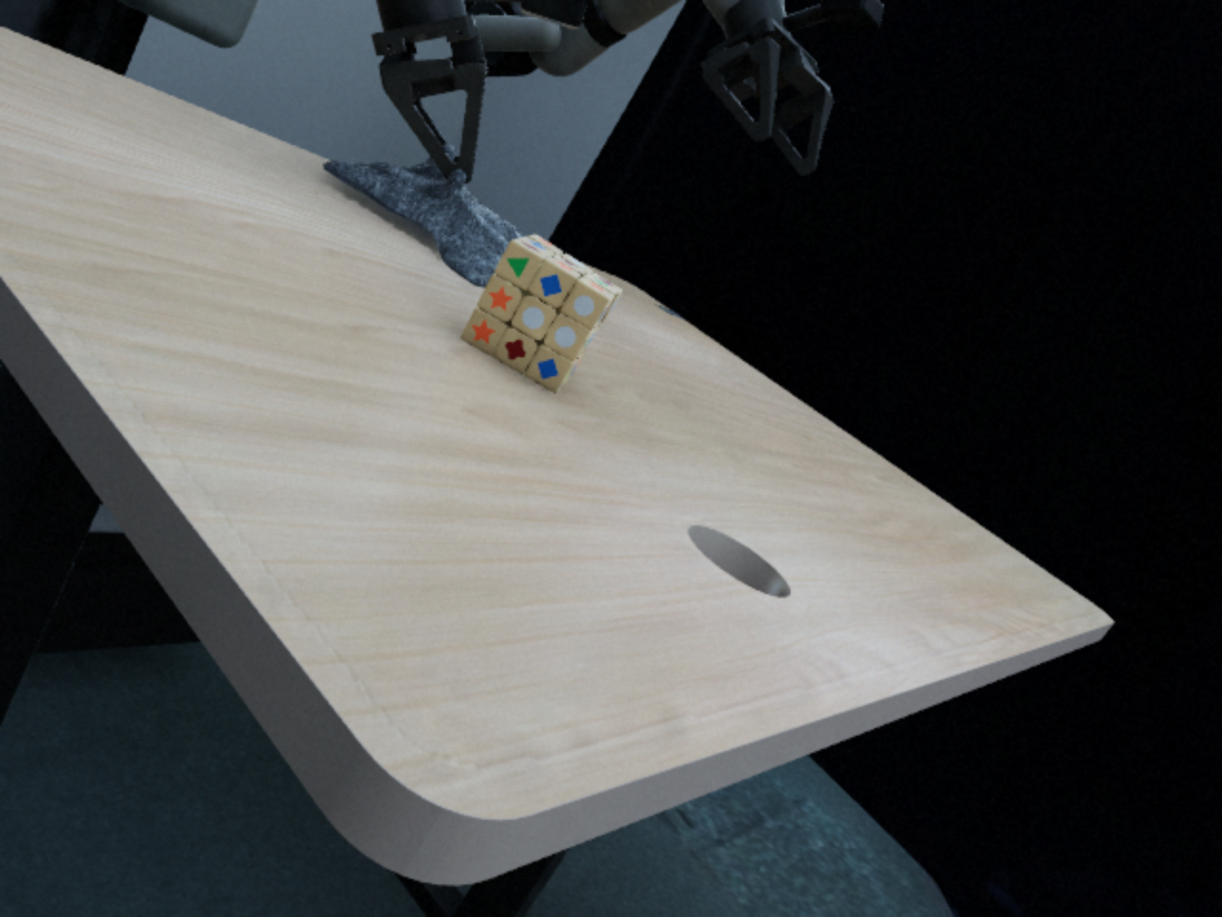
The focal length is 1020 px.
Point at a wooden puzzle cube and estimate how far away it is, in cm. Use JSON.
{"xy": [560, 308], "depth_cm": 50.7}
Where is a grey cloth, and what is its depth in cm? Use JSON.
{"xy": [463, 247], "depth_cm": 68.0}
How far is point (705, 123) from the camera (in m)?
2.317
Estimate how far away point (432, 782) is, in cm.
19.9
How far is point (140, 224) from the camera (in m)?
0.407
